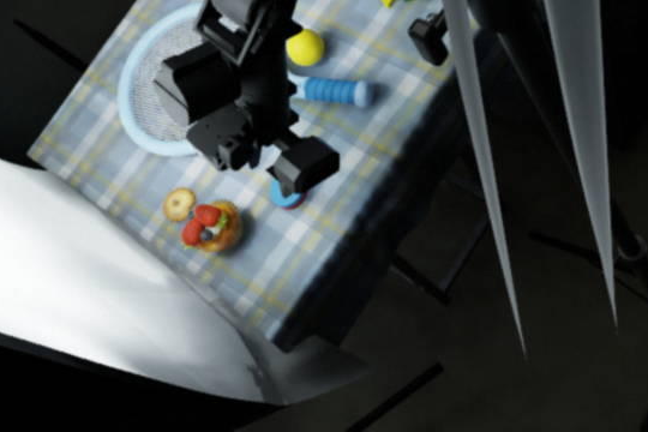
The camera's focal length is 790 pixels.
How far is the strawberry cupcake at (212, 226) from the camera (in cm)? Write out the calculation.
Physical size ≈ 7.2 cm
Endpoints: (181, 237), (241, 218)
Size in the image = √((241 - 181)² + (237 - 218)²) = 63 px
Depth = focal length × physical size / size in the image = 790 × 7.2 / 63 = 90.3 cm
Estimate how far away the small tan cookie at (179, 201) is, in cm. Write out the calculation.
Physical size ≈ 4.6 cm
Endpoints: (169, 219), (188, 188)
Size in the image = √((188 - 169)² + (219 - 188)²) = 36 px
Depth = focal length × physical size / size in the image = 790 × 4.6 / 36 = 100.9 cm
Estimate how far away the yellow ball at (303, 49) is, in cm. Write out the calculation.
Physical size ≈ 4.7 cm
Endpoints: (290, 58), (321, 38)
Size in the image = √((321 - 290)² + (58 - 38)²) = 37 px
Depth = focal length × physical size / size in the image = 790 × 4.7 / 37 = 100.4 cm
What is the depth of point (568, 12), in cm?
30.6
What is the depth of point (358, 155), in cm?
96.3
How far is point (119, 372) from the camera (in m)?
0.821
